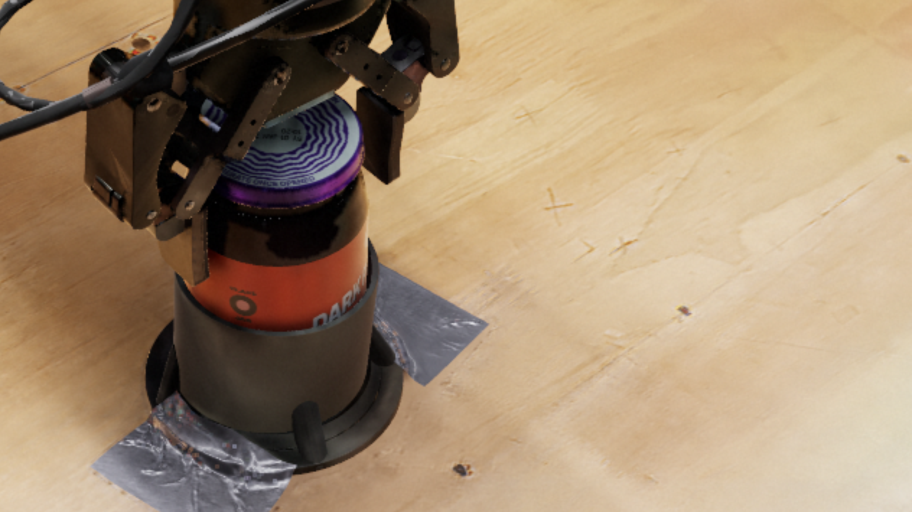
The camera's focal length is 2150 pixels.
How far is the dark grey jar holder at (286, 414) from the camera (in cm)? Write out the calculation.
Physical size ≈ 9.4 cm
Opposite edges: (174, 313), (364, 448)
Apparent size = √((364 - 174)² + (448 - 313)²) = 233 px
Depth = focal length · physical size / apparent size = 2150 · 9.4 / 233 = 86.7 cm
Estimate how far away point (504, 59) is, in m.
1.06
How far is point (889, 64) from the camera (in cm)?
109.7
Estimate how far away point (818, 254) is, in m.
0.99
